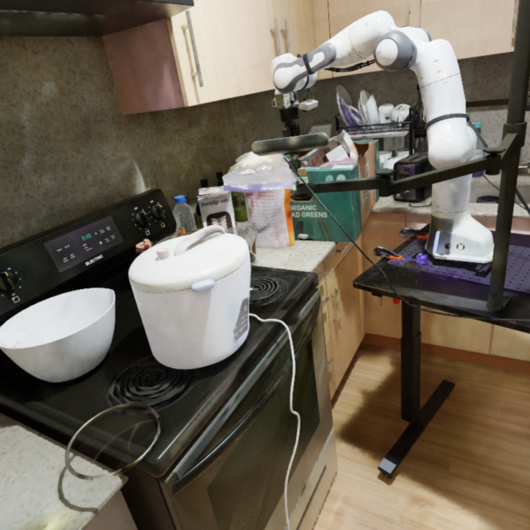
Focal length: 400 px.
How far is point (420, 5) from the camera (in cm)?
176.6
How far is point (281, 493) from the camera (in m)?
1.183
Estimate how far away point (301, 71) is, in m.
1.346
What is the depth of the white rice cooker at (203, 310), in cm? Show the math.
Real size ~ 28.9 cm
Edges: (180, 236), (219, 360)
Size in pixels = sqrt((219 - 180)**2 + (360 - 236)**2) = 130 px
Distance from the camera = focal length * real size / size in pixels = 400 * 28.9 / 130 = 88.9 cm
